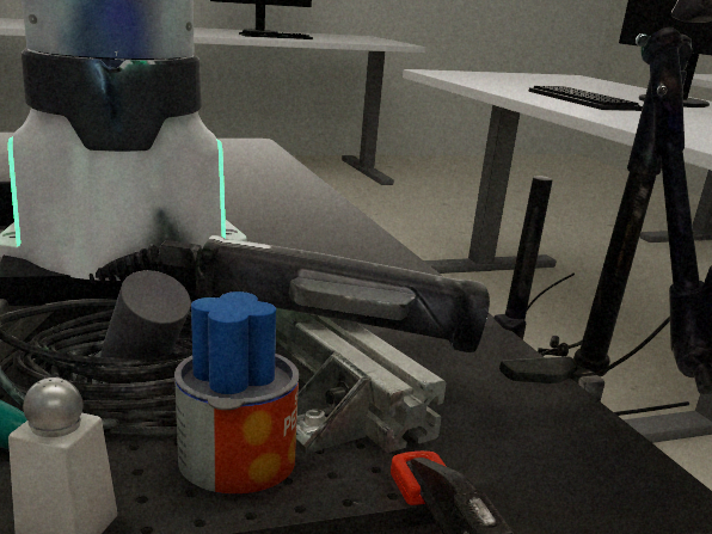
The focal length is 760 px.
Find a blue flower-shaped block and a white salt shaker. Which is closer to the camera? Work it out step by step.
Blue flower-shaped block: pixel (219, 336), depth ≈ 37.1 cm
White salt shaker: pixel (72, 461), depth ≈ 32.5 cm
Compare the depths: 32.5 < 37.1
Closer to the camera: white salt shaker
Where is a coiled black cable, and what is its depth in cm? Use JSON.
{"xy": [143, 396], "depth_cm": 43.8}
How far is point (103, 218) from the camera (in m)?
0.508
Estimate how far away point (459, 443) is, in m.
0.473
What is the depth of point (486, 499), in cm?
34.3
